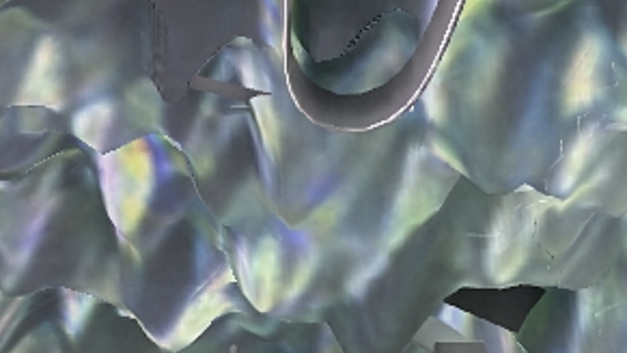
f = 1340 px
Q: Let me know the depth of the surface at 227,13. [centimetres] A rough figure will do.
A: approximately 15 cm
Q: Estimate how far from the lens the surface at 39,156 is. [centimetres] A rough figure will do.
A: approximately 17 cm
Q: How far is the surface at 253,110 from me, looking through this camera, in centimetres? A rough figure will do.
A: approximately 16 cm
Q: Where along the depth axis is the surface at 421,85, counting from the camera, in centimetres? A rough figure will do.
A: approximately 15 cm
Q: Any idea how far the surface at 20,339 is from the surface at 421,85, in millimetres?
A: approximately 78 mm
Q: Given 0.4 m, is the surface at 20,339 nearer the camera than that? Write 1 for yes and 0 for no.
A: 1
